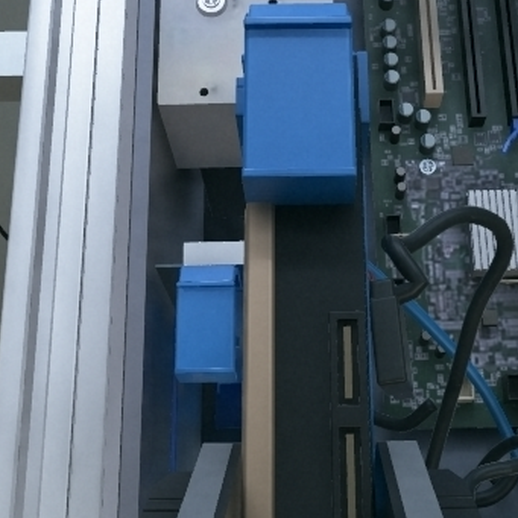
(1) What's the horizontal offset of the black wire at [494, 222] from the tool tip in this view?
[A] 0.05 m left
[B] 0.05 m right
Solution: [B]
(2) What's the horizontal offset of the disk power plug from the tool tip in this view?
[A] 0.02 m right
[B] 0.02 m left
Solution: [A]
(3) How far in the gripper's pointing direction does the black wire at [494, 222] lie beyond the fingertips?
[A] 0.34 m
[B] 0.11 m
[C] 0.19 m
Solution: [B]
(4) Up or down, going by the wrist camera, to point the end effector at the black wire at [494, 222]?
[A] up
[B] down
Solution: [A]
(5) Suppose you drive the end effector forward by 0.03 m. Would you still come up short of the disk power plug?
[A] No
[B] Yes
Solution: [B]
